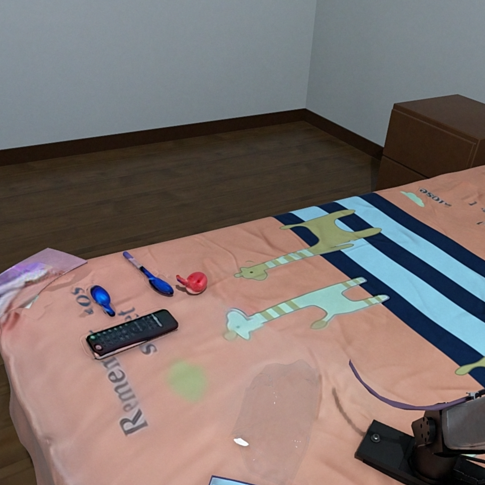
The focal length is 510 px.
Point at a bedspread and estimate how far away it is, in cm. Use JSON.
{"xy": [244, 322], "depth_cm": 104.0}
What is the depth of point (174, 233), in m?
2.20
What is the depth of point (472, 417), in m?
0.59
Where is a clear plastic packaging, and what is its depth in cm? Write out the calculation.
Pixel: (289, 421)
Endpoints: (241, 405), (311, 431)
Span in the image = sqrt((311 - 241)**2 + (431 - 405)**2) = 75 px
Actual span ~ 12.5 cm
Distance from the camera = focal length * actual span / span in the image = 510 * 12.5 / 75 = 85.0 cm
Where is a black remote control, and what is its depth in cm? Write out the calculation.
Pixel: (156, 322)
Endpoints: (90, 348), (173, 317)
Span in the image = sqrt((173 - 90)**2 + (348 - 317)**2) = 89 px
Actual span ~ 16.7 cm
Distance from the camera = focal length * actual span / span in the image = 510 * 16.7 / 89 = 95.7 cm
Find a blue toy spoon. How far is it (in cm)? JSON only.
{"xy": [158, 286], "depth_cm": 108.3}
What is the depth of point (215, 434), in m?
0.82
